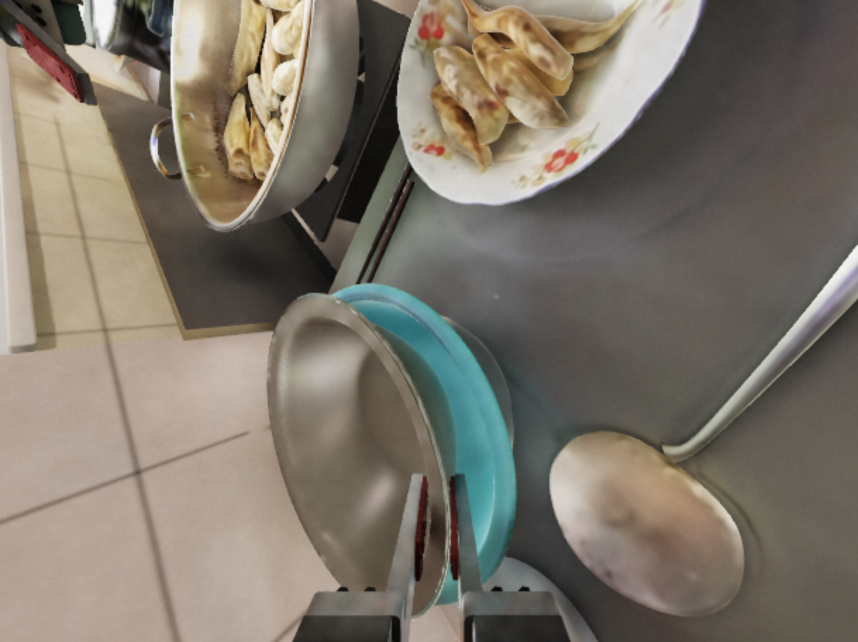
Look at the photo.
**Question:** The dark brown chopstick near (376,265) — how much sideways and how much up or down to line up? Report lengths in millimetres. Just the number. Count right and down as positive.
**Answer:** -75, -135

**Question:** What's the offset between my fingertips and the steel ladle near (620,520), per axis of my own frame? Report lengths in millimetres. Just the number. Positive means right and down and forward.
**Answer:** 123, 52, 42

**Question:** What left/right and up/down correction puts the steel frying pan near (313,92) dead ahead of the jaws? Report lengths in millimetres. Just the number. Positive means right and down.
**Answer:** -105, -268

